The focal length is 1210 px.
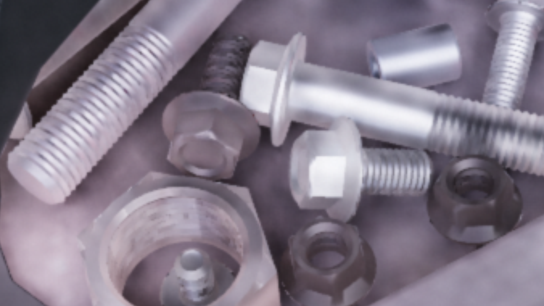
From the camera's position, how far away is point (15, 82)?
0.423ft

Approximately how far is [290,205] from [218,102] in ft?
0.07

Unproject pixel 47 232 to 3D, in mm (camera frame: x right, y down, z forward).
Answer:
(-34, 12, 182)

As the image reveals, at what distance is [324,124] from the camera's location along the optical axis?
0.591 feet

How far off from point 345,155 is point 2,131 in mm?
52

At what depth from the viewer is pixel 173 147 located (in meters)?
0.18

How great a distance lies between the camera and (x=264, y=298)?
0.532ft

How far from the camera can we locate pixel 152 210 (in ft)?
0.56

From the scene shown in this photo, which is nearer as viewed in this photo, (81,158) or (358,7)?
(81,158)

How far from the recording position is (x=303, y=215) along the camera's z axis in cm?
18.1

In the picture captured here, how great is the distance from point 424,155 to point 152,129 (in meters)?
0.04

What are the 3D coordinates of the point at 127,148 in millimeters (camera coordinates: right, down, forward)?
(-23, -1, 190)

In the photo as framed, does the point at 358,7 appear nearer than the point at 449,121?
No

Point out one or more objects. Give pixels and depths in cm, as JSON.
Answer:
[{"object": "long silver bolt", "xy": [375, 115], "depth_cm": 17.7}, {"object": "stubby flange bolt", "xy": [317, 165], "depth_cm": 16.9}, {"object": "dark flange nut", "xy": [327, 232], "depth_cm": 17.2}, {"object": "large hex nut", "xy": [166, 218], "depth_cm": 17.2}]

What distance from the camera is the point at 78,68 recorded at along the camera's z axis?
0.20 m

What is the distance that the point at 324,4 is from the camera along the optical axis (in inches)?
8.03

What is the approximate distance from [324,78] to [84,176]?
0.128 feet
